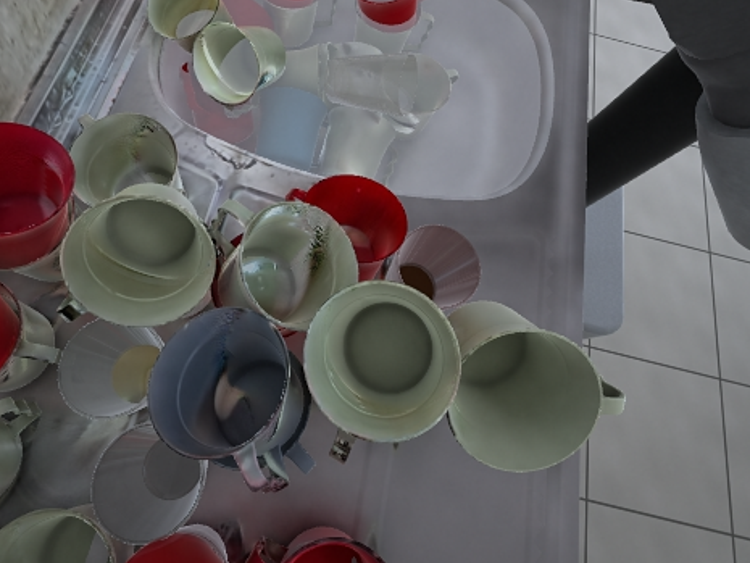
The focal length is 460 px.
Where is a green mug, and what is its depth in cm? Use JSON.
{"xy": [508, 405], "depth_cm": 32.0}
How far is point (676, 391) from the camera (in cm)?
133.8
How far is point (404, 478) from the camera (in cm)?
39.4
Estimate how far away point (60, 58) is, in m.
0.458
